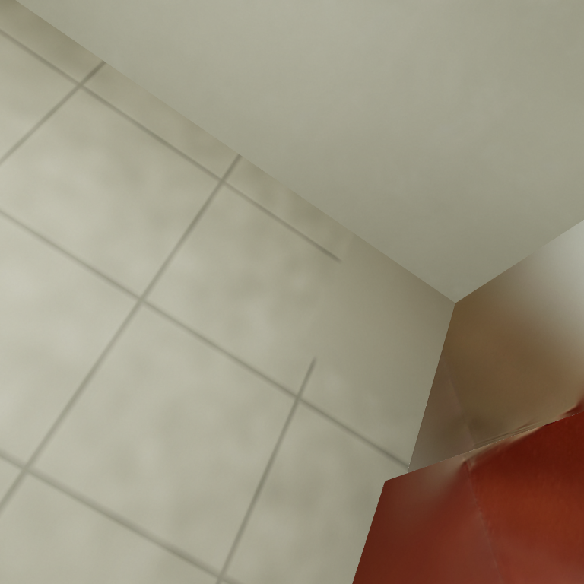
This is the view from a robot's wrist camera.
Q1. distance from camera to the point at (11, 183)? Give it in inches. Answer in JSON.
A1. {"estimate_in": 58.8}

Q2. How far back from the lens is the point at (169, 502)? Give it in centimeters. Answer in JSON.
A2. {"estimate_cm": 134.0}

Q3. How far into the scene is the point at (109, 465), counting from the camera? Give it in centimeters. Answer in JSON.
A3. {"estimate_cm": 131.8}

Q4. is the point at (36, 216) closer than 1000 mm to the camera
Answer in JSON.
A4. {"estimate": false}

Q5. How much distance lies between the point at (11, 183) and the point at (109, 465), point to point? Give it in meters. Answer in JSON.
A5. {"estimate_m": 0.695}

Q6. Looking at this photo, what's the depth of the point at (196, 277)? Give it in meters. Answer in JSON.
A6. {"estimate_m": 1.607}

